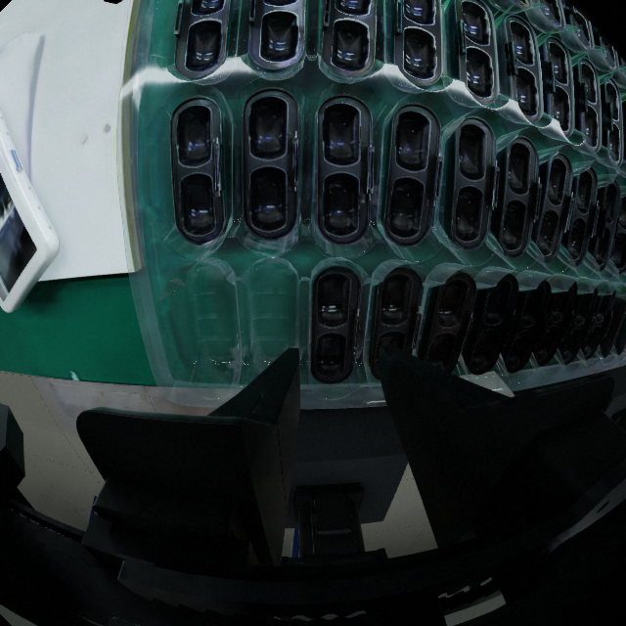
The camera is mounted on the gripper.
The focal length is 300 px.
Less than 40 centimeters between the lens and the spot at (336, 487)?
yes
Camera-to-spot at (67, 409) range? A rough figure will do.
approx. 117 centimeters
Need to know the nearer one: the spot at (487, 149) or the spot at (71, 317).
the spot at (487, 149)
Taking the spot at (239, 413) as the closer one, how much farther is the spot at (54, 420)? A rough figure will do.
approx. 115 centimeters
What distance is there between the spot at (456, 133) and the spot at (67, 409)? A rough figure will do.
approx. 185 centimeters
